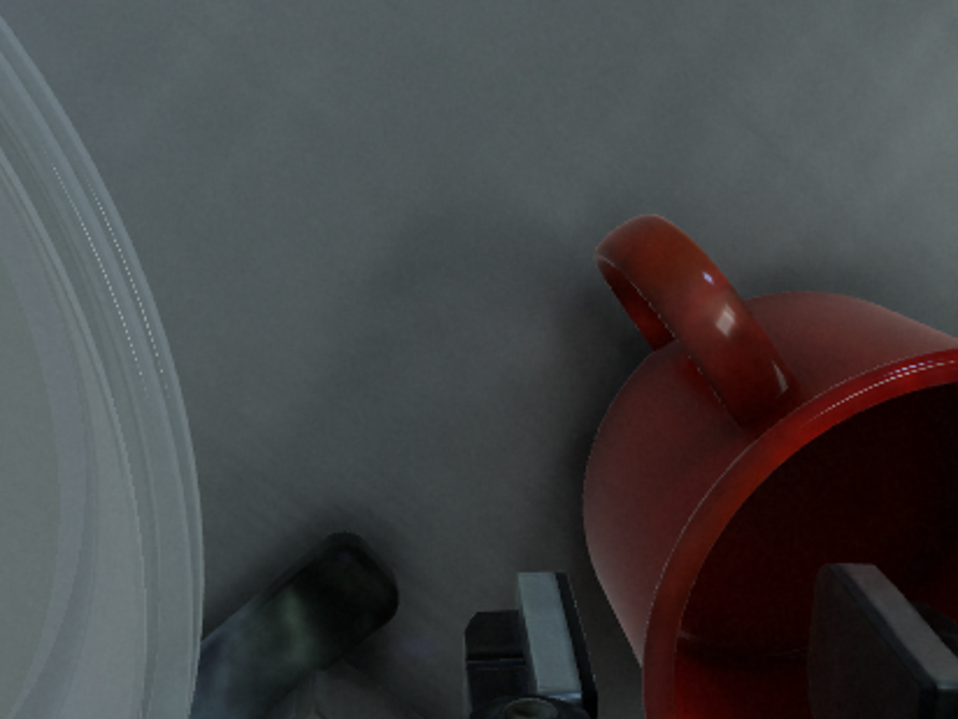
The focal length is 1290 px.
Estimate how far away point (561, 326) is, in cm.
24.8
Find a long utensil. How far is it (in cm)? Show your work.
Position in the image: (280, 634)
Edge pixels: (236, 612), (294, 688)
Apparent size = √((294 - 236)² + (688 - 612)²) = 96 px
Physical size ≈ 1.9 cm
Depth = focal length · physical size / apparent size = 1290 · 1.9 / 96 = 25.5 cm
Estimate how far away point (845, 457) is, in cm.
26.0
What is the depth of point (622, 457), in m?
0.230
